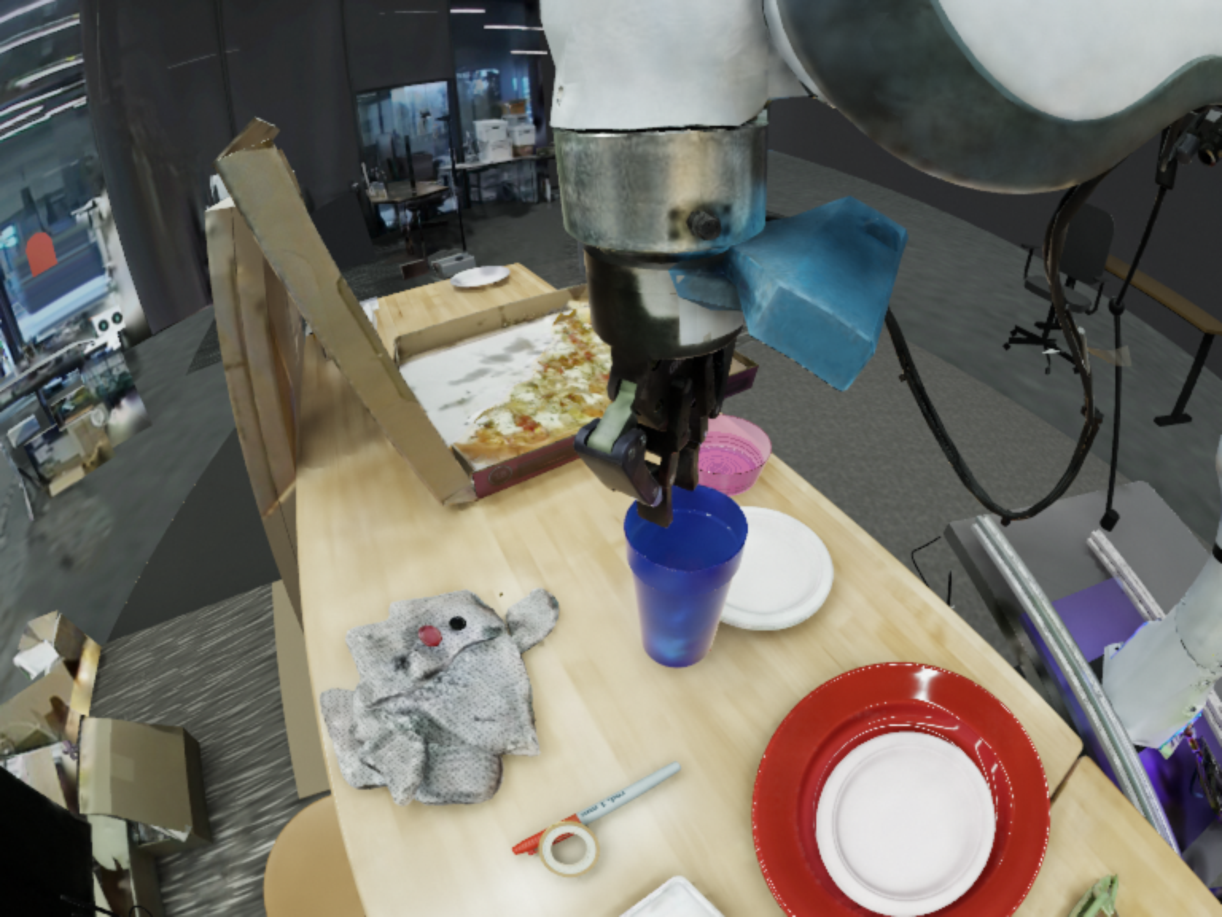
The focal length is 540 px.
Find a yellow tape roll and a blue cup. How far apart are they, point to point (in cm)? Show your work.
Yellow tape roll: at (589, 863), depth ~ 29.8 cm
Blue cup: at (712, 537), depth ~ 42.3 cm
Gap in the image plane ~ 23.8 cm
Depth gap = 42.3 - 29.8 = 12.5 cm
Straight-line distance = sqrt(gap in the image plane**2 + depth gap**2) = sqrt(23.8**2 + 12.5**2) = 26.9 cm
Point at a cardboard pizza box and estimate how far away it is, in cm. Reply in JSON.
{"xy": [263, 195], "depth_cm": 32.7}
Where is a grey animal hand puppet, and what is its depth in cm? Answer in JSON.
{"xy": [459, 669], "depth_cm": 42.0}
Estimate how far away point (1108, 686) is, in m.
0.414
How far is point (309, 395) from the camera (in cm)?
86.6
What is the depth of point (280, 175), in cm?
32.0
